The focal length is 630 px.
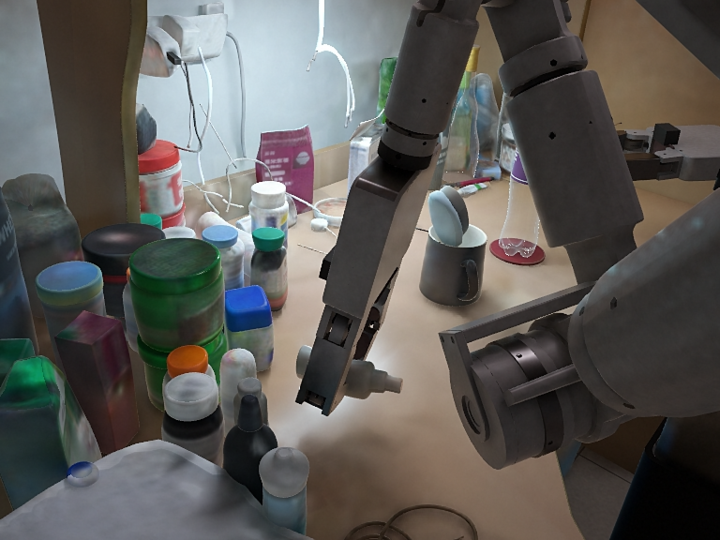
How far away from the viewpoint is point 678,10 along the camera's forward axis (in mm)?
218

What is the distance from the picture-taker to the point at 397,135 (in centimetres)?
51.5

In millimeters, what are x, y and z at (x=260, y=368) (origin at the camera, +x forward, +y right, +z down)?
(781, -124, 122)

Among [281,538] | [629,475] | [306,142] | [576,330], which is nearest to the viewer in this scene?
[576,330]

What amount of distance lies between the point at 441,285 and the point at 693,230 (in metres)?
0.663

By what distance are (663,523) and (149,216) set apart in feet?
2.461

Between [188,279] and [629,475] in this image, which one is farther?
[629,475]

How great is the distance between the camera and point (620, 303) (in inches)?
12.44

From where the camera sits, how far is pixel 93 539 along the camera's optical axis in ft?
1.526

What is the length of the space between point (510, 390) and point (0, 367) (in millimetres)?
450

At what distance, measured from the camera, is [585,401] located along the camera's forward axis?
1.419 ft

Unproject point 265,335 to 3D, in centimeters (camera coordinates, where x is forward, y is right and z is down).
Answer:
(76.2, -11.4, 7.9)

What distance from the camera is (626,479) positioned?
1669 mm

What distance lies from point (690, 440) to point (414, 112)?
0.438 metres

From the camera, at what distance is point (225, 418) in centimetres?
67.0

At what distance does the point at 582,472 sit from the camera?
168.0 centimetres

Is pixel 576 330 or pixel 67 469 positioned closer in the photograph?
pixel 576 330
